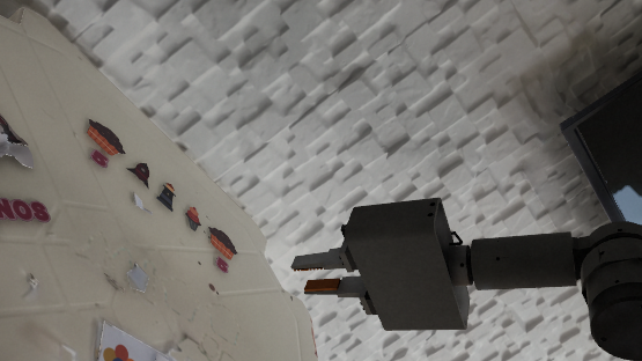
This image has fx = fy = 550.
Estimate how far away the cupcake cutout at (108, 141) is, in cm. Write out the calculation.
True size ≈ 4.5 cm
Endpoints: (89, 122), (120, 153)
Size in the image = sqrt((120 - 89)^2 + (153 - 122)^2) = 44 px
Distance from the camera = focal length * true size / size in the image = 550 * 4.5 / 44 = 56.2 cm
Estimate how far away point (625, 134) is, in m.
0.764
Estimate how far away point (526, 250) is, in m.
0.464
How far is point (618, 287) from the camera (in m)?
0.382
